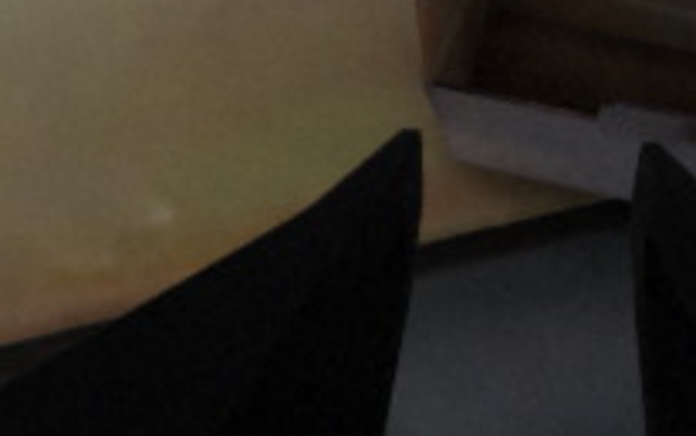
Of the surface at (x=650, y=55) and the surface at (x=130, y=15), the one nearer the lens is the surface at (x=650, y=55).
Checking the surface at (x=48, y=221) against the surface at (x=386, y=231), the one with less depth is the surface at (x=386, y=231).
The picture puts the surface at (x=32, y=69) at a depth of 31 centimetres.
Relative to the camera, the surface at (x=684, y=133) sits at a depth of 15 centimetres.
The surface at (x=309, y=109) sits 28 centimetres from the camera.
